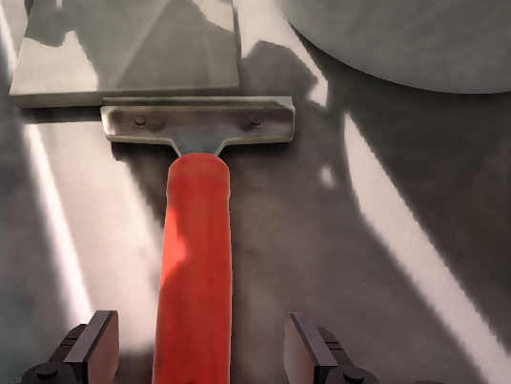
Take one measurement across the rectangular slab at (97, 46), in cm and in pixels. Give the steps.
Real size ≈ 12.7 cm
Edges: (20, 50), (235, 40)
Size in the image = sqrt((235 - 20)^2 + (50 - 40)^2) = 215 px
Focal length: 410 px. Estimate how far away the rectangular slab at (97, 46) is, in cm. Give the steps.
Depth = focal length * real size / size in the image = 410 * 12.7 / 215 = 24.2 cm
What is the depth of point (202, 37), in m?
0.244
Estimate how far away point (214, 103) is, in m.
0.225
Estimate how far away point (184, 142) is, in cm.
21.0
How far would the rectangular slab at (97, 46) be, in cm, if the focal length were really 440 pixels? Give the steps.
Depth = focal length * real size / size in the image = 440 * 12.7 / 215 = 26.0 cm
